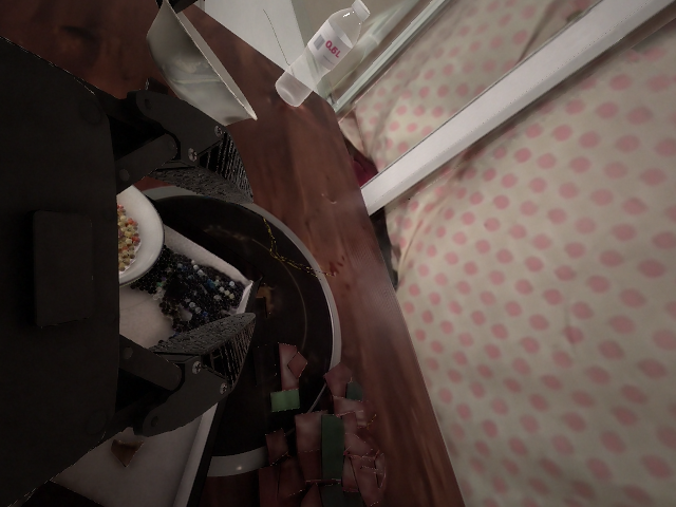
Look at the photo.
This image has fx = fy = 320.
> Determine which is closer to the fingertips between point [300, 490] and point [263, 316].
point [263, 316]
> Which way should I jog the tool to line it up with the green offcut at pixel [327, 445], left or right?
right
> Distance and direction, both horizontal and vertical, from the gripper's aim to point [182, 91]? Roughly is fine.
left by 0.07 meters, up by 0.13 meters
